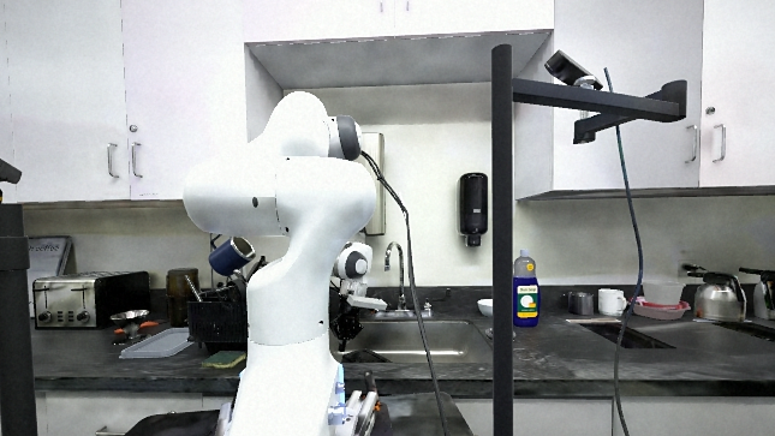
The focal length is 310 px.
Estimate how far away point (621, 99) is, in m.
0.38
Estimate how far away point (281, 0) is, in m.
0.97
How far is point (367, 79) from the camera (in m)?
1.24
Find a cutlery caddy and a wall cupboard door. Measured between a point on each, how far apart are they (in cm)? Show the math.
Cutlery caddy: pixel (231, 333), depth ≈ 82.6 cm
Wall cupboard door: pixel (87, 21), depth ≈ 100.3 cm
Offset across the image ≈ 110.9 cm
Depth offset = 100.3 − 82.6 = 17.7 cm
Distance = √(offset across the image² + depth offset²) = √(110.9² + 17.7²) = 112.3 cm
